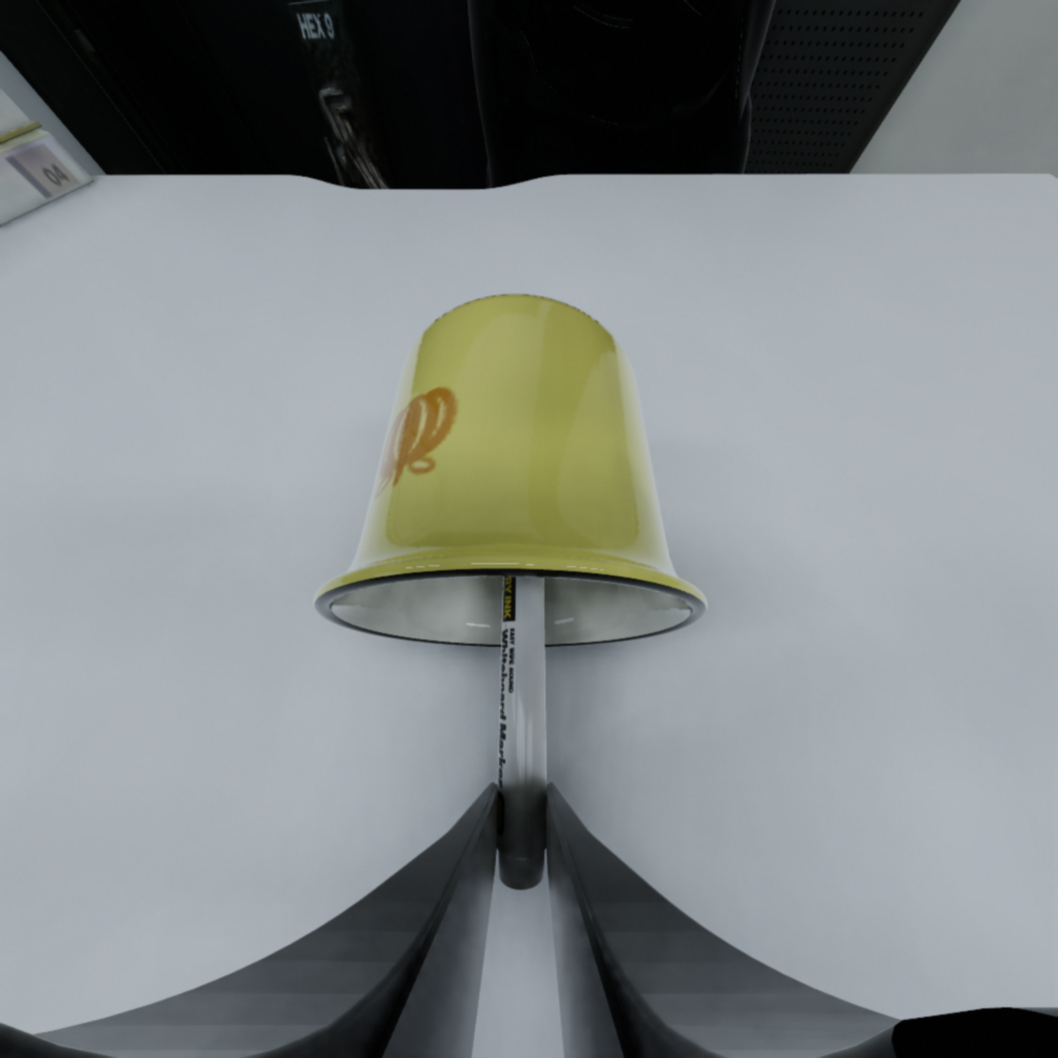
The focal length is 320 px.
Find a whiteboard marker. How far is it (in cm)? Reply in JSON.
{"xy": [522, 609], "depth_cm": 10.6}
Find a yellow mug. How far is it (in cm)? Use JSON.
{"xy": [553, 491], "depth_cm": 5.9}
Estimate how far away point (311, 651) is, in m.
0.132
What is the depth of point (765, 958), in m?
0.097
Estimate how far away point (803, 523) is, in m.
0.156
